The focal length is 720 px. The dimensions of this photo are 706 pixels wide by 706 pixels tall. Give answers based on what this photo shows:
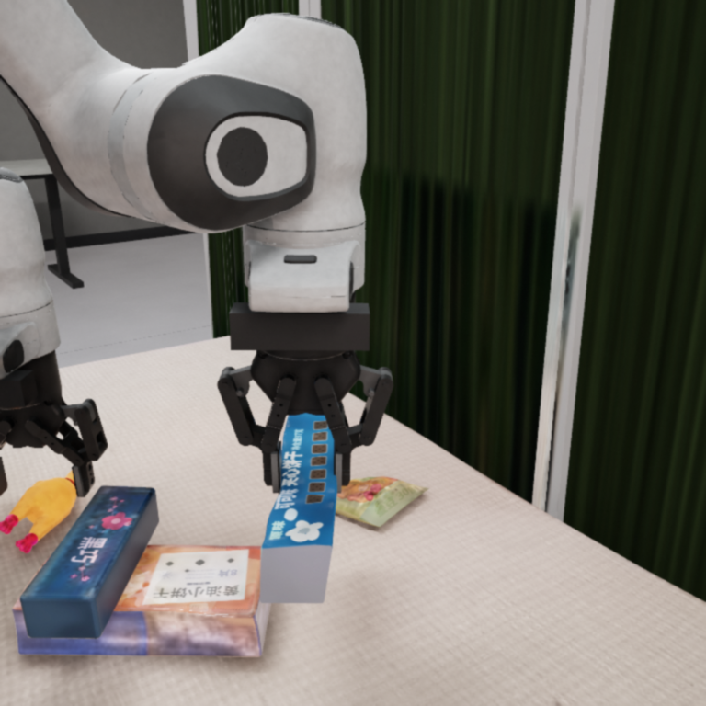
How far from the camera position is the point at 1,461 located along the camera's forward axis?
76.4 cm

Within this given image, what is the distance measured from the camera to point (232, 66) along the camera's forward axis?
416mm

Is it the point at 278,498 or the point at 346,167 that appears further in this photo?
the point at 278,498

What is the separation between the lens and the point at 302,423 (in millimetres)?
651

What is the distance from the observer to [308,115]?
437mm

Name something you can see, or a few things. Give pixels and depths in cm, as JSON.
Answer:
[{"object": "rubber chicken", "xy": [46, 511], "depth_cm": 74.2}, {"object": "dark blue box", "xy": [117, 530], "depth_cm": 61.1}, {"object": "blue snack package", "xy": [300, 541], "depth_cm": 48.1}, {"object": "green snack bag", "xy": [364, 493], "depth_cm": 77.8}]

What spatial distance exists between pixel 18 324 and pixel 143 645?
0.308 m

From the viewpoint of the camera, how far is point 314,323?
0.463 meters

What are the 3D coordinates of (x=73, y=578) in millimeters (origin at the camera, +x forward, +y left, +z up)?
(551, 214, -172)

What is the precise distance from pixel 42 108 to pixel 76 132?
0.098ft

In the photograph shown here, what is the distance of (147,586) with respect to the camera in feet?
1.973

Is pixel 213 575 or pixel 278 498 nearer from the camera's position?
pixel 278 498

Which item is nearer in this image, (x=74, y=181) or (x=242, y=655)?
(x=74, y=181)

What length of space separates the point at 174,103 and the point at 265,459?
0.947 ft

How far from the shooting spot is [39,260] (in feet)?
2.203

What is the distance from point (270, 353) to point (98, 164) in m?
0.172

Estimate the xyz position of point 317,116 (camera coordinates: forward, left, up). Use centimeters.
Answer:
(45.3, 2.2, 14.9)

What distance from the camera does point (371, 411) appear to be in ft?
1.827
